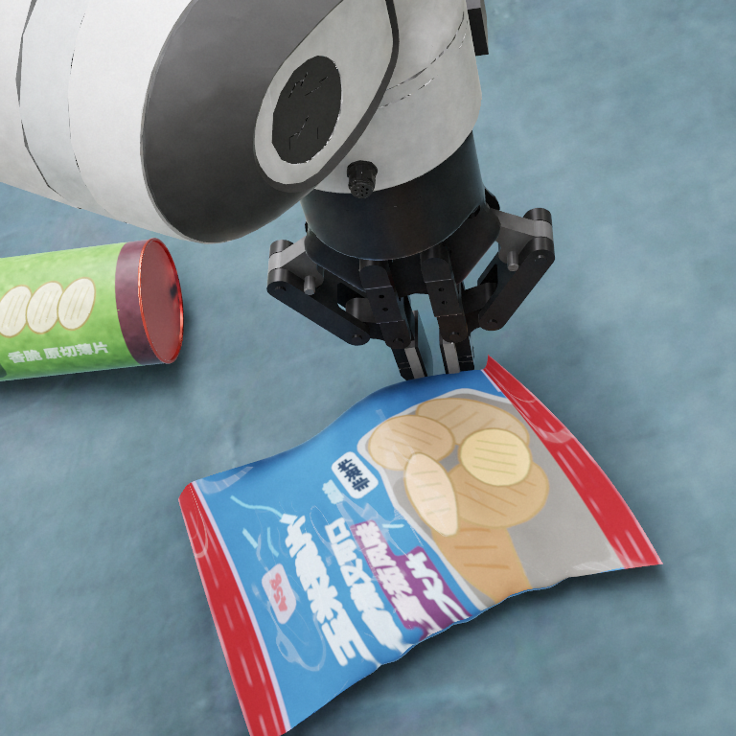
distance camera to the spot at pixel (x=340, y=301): 65.5 centimeters
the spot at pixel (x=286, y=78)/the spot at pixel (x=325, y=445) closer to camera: the spot at pixel (x=286, y=78)
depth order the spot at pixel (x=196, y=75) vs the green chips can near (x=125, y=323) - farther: the green chips can near (x=125, y=323)
